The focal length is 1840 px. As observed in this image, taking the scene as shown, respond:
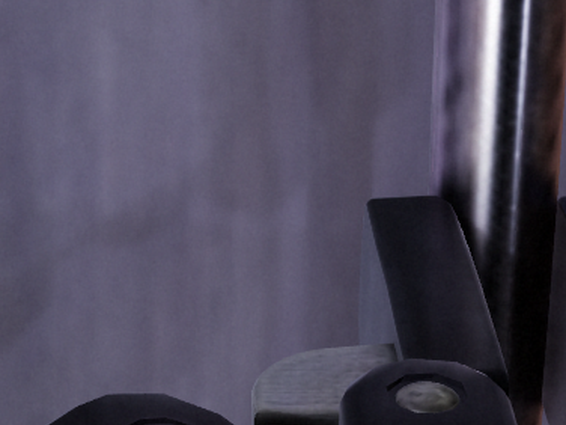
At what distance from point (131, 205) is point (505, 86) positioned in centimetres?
3.8

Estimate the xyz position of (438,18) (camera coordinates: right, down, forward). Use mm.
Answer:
(14, -17, 161)

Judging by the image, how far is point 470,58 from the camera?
0.521 feet

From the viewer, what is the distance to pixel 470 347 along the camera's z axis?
14.0 cm

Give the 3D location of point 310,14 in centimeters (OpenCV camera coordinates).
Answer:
(0.3, -2.1, 19.2)

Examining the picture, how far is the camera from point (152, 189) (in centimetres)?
17.6

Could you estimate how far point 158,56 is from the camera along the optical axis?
17.2cm

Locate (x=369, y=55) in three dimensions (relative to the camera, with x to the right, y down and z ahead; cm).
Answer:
(1.0, -1.7, 20.4)

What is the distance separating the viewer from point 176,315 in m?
0.185

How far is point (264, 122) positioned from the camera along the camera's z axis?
0.622 ft

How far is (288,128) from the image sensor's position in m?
0.194

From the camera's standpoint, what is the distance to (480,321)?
0.472ft

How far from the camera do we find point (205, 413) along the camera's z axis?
12.3 cm
